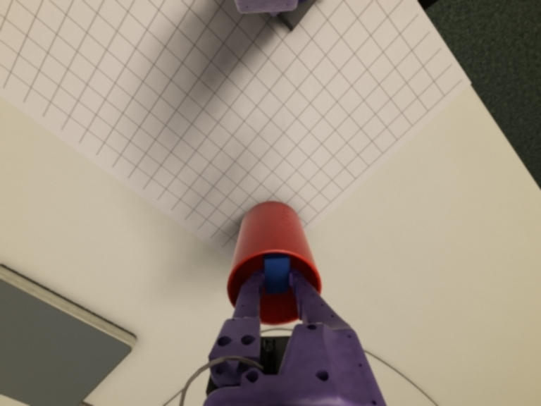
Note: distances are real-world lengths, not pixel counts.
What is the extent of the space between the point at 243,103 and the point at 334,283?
230 millimetres

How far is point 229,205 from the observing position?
0.233 metres

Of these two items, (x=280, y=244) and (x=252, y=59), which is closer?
(x=280, y=244)

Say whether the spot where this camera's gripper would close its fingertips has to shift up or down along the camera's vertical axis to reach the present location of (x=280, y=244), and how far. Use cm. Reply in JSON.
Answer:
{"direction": "up", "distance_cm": 2.6}

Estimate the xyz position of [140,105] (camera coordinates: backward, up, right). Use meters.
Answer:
(-0.197, 0.088, -0.118)

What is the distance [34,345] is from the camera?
0.916 ft

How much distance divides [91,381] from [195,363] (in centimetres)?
14.2

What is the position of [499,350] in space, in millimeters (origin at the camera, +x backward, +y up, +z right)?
(-321, -218, 338)

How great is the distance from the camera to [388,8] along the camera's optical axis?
175mm

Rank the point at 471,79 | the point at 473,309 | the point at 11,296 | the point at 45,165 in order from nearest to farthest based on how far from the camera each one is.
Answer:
the point at 45,165 < the point at 11,296 < the point at 473,309 < the point at 471,79

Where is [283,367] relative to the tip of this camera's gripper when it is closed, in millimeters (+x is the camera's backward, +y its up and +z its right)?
(91, -6, 4)

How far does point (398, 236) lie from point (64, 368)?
468 mm

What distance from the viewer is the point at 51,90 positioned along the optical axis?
192mm

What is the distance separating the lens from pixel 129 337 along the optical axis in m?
0.286

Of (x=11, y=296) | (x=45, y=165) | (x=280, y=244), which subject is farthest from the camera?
(x=11, y=296)

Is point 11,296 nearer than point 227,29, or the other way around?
point 227,29

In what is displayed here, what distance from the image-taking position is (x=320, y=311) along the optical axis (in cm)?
12.1

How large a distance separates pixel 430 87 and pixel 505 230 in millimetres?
192

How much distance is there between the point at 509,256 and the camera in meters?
0.263

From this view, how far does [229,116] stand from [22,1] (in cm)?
17.7

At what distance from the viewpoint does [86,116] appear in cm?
19.9

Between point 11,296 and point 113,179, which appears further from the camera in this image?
point 11,296

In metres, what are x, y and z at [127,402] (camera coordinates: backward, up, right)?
(-0.349, -0.319, -0.229)

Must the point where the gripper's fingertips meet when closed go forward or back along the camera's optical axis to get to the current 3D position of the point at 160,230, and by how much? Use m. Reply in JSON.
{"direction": "forward", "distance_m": 0.071}

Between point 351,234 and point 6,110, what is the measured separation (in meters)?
0.356

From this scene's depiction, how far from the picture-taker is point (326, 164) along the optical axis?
21.9 centimetres

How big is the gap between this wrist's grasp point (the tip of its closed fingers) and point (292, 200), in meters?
0.086
